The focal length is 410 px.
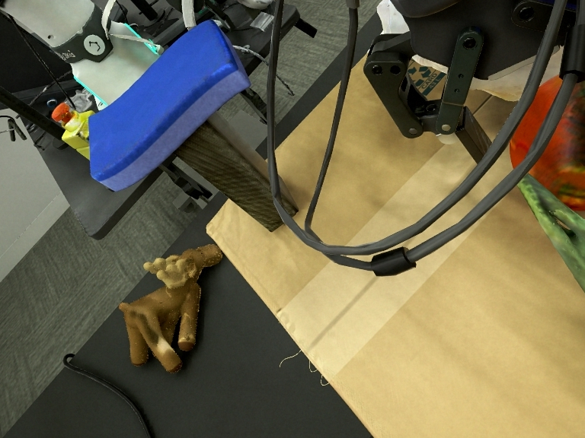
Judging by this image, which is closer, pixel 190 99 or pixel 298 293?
pixel 190 99

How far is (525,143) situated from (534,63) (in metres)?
0.083

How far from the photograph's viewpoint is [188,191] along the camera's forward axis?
816 mm

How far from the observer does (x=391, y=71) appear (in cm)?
22.1

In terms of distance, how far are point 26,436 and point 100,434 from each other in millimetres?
195

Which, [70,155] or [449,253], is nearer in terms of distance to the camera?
[449,253]

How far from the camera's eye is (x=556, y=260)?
23.3 centimetres

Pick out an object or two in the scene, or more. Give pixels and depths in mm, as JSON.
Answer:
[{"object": "brown plush toy", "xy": [148, 320], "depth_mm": 658}, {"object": "wavy blue block", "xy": [180, 99], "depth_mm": 244}]

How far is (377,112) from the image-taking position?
36.5cm

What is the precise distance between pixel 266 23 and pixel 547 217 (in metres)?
0.769

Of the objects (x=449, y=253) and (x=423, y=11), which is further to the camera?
(x=449, y=253)

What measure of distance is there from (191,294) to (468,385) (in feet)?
1.813

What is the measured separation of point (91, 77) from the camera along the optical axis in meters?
0.818

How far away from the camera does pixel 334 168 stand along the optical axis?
1.175 feet

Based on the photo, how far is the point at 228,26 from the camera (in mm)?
883

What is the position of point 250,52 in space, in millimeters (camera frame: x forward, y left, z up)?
(801, 79, 320)

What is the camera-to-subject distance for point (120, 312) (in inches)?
32.38

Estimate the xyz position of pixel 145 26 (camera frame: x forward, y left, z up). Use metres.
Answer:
(1.145, 0.393, 0.520)
